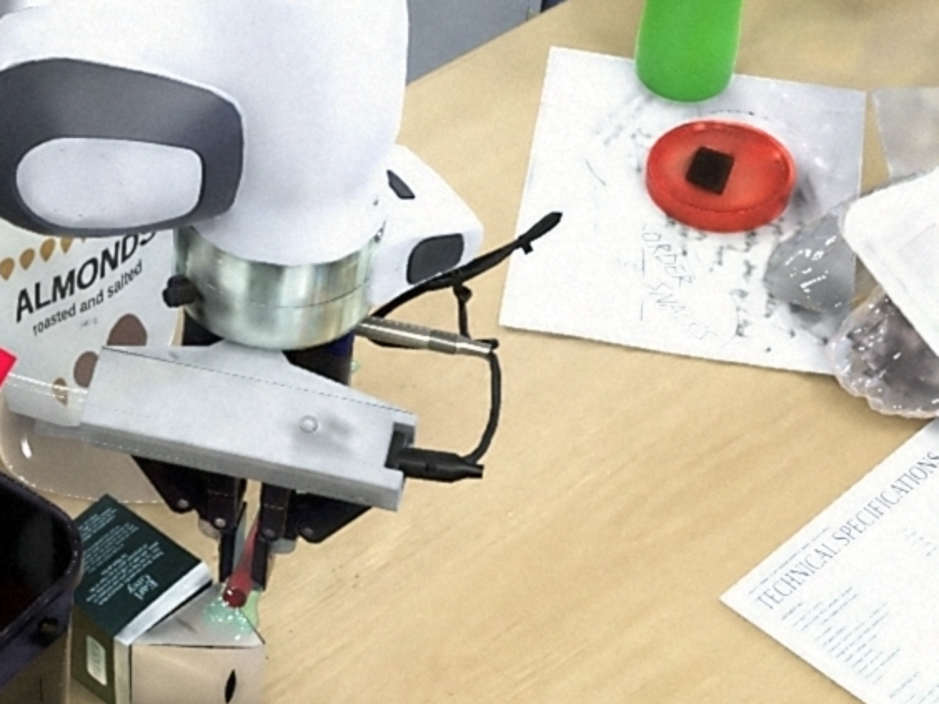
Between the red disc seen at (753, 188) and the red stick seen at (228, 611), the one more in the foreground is the red stick.
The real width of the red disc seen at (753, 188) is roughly 0.10 m.
